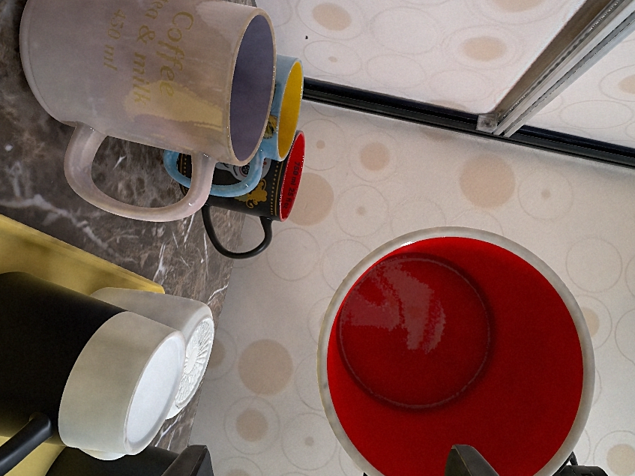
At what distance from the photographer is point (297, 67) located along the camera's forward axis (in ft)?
1.165

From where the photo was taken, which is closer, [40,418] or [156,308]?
[40,418]

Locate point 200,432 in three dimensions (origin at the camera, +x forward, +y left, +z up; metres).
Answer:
(0.783, 0.224, -0.375)

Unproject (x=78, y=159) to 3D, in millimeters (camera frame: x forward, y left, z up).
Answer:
(239, 138, 45)

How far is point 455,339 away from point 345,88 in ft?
2.231

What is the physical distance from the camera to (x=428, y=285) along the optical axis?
7.80 inches

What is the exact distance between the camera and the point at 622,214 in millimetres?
770

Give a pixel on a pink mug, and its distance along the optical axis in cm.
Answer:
(212, 62), 19.8 cm

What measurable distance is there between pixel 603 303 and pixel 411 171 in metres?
0.434

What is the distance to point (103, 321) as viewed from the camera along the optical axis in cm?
22.0

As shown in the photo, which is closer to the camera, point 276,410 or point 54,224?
point 54,224

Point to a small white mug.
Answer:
(402,374)

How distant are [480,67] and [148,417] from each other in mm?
635

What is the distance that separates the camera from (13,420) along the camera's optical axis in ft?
0.656

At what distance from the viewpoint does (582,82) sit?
59.3 centimetres

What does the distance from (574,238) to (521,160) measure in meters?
0.179

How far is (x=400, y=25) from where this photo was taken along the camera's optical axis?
1.890 feet

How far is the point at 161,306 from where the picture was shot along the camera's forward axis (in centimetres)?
31.4

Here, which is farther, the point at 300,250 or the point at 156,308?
the point at 300,250
